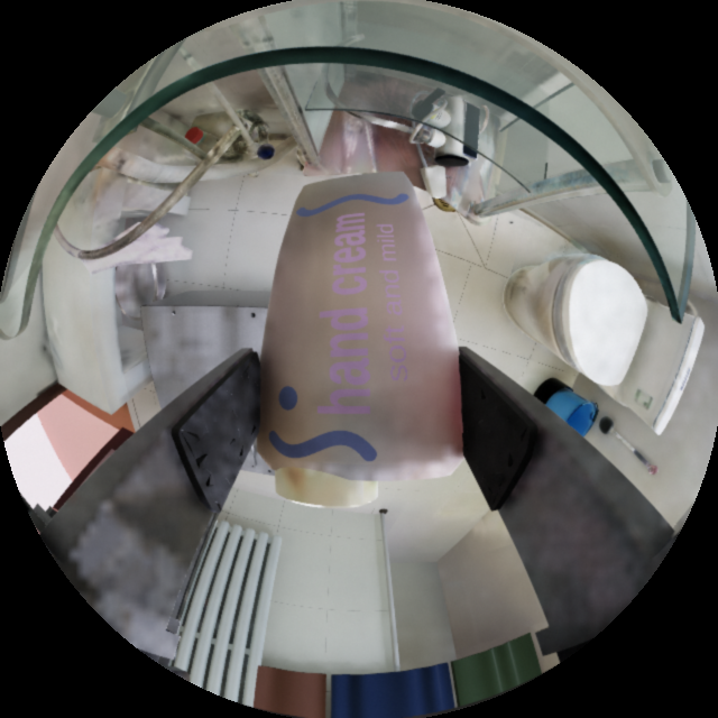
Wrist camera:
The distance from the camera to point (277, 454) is 6.8 cm.
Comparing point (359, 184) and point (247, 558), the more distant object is point (247, 558).
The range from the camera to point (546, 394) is 96.9 cm.
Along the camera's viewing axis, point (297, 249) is 8.4 cm out.
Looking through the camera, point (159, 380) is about 62.5 cm away.
